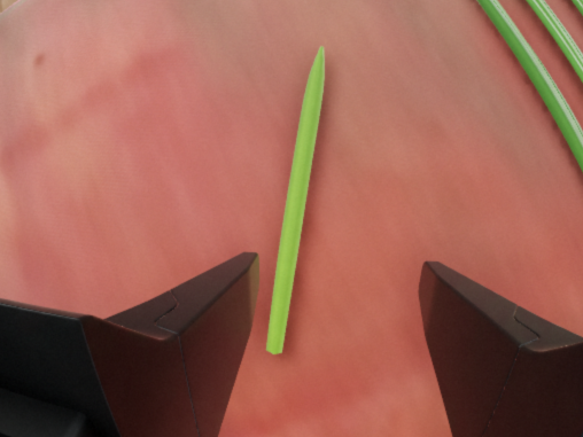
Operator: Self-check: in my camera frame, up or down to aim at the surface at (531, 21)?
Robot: up
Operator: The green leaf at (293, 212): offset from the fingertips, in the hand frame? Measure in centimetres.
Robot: 1.5 to the left / 0.8 up / 2.8 forward
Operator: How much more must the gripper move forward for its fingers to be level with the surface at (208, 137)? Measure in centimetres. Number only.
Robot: 4.3
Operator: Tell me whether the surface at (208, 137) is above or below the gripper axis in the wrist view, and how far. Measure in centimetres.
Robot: 3.2 up
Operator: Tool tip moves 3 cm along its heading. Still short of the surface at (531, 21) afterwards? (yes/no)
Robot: Yes.
